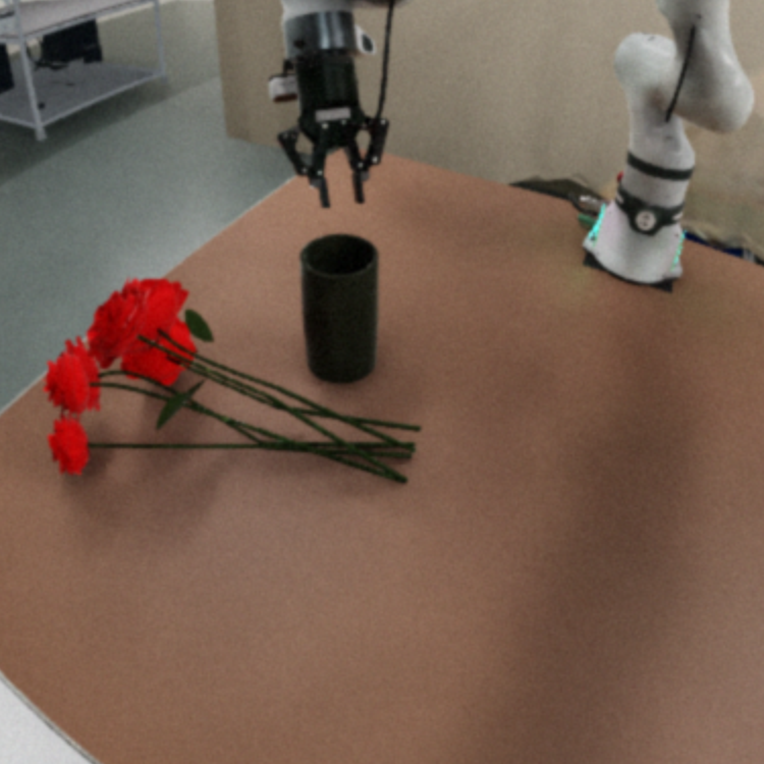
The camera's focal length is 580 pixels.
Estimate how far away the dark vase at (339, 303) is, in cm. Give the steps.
True size ~ 18.4 cm
Opposite edges: (339, 234), (339, 383)
Apparent size = 383 - 234 = 149 px
Depth = focal length * true size / apparent size = 580 * 18.4 / 149 = 71.6 cm
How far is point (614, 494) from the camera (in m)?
0.603
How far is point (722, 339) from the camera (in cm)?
82.1
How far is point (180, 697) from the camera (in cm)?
40.6
